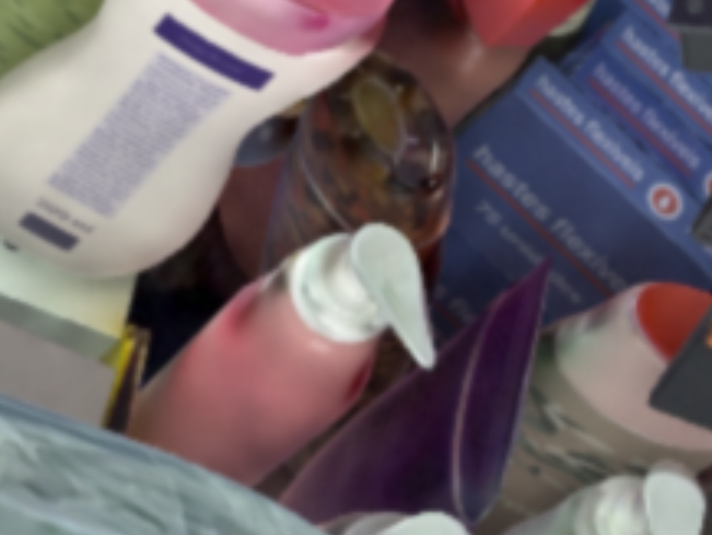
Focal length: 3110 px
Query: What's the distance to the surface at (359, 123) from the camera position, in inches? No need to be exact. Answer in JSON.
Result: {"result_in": 32}
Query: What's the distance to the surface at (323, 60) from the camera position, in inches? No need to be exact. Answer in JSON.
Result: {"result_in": 29}
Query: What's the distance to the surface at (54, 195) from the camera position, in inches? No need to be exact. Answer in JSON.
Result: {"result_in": 33}
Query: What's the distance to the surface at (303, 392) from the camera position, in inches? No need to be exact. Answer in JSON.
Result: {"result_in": 33}
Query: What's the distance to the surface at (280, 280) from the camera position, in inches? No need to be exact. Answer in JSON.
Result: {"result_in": 32}
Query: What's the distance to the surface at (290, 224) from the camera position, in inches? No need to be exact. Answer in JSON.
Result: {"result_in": 34}
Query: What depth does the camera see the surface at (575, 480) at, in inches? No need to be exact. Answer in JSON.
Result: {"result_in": 34}
